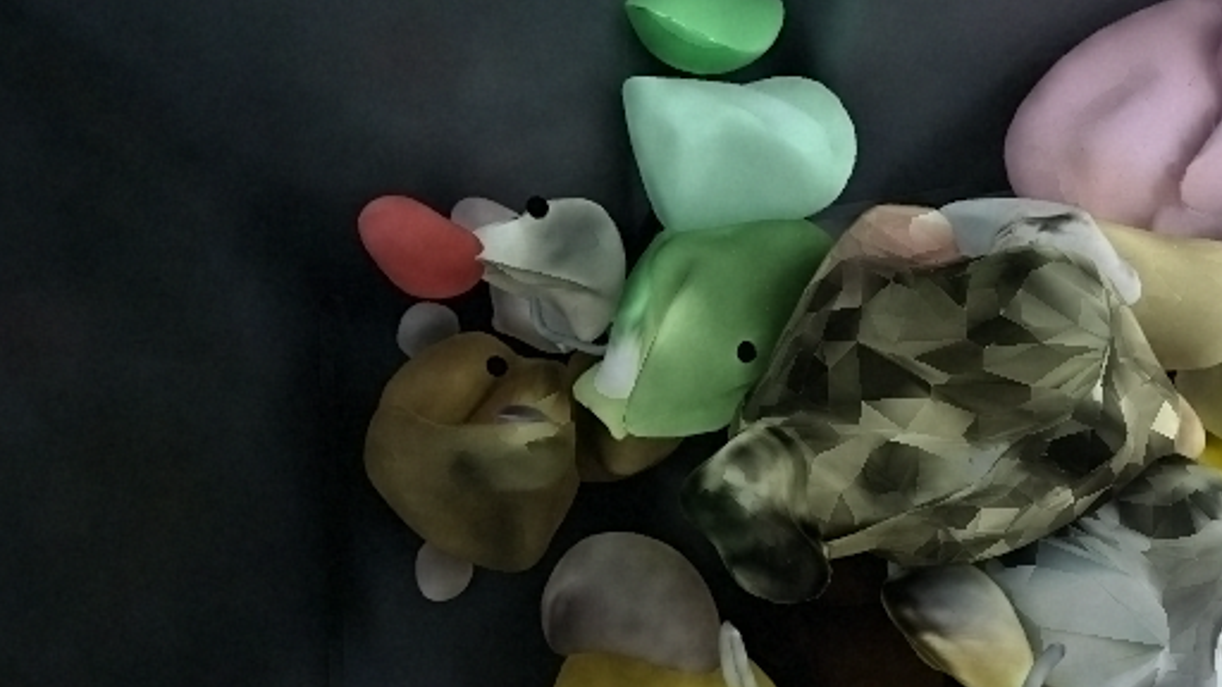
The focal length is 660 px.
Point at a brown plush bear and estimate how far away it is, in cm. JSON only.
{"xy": [452, 447], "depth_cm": 10.5}
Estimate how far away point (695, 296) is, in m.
0.097
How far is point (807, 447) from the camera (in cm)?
8.4
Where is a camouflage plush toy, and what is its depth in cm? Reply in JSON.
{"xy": [886, 397], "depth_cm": 8.1}
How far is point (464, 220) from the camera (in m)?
0.130
